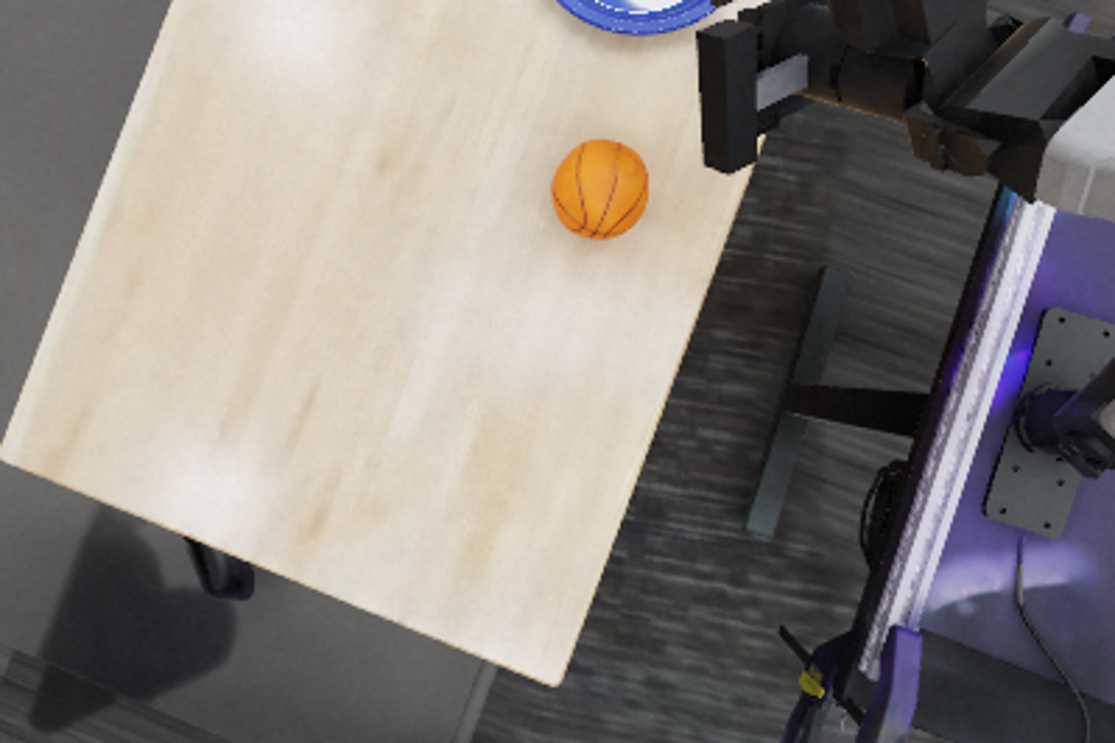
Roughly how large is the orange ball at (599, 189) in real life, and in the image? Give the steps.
Physical span ≈ 8.5 cm
Endpoints: (599, 140), (599, 240)
Span in pixels = 240 - 140 = 100 px
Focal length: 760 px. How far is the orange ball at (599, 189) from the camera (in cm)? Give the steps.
Depth = focal length * physical span / span in pixels = 760 * 8.5 / 100 = 64.6 cm
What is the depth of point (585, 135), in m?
0.722
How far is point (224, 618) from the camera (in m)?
1.735
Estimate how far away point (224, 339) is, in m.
0.735
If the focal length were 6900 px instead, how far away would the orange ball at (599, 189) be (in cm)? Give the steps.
Depth = focal length * physical span / span in pixels = 6900 * 8.5 / 100 = 586.5 cm
